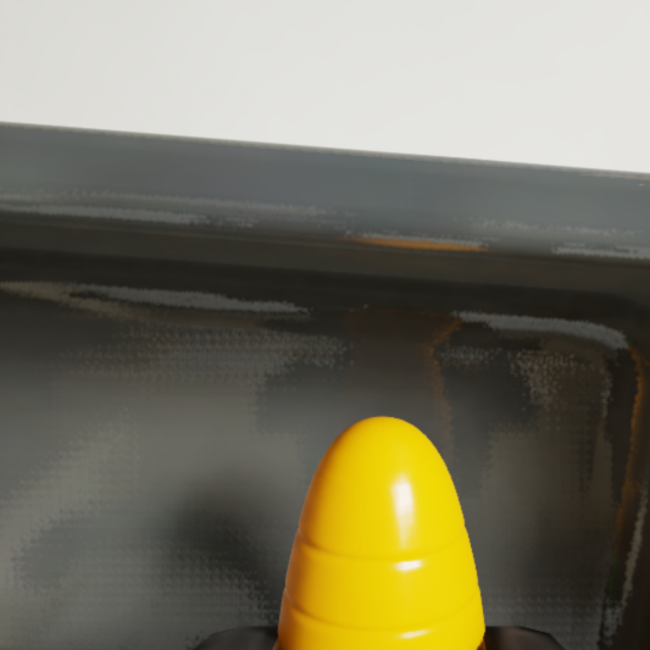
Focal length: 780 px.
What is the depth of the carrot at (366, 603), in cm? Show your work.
Physical size ~ 3.2 cm
Edge pixels: (281, 603), (481, 605)
Apparent size = sqrt((481 - 281)**2 + (605 - 603)**2) = 200 px
Depth = focal length * physical size / apparent size = 780 * 3.2 / 200 = 12.5 cm
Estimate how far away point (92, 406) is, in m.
0.177
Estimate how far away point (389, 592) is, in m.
0.114
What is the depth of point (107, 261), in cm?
16.1
